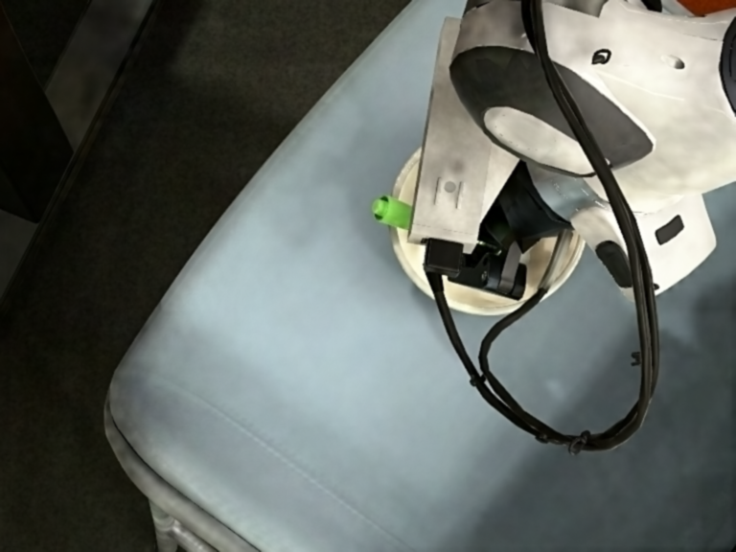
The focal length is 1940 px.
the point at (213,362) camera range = 1.30 m
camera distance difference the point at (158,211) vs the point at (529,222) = 0.83 m
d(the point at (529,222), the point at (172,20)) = 0.97 m
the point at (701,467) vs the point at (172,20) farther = the point at (172,20)
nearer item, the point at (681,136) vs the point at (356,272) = the point at (681,136)
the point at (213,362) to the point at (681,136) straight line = 0.43 m
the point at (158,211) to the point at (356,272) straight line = 0.69 m
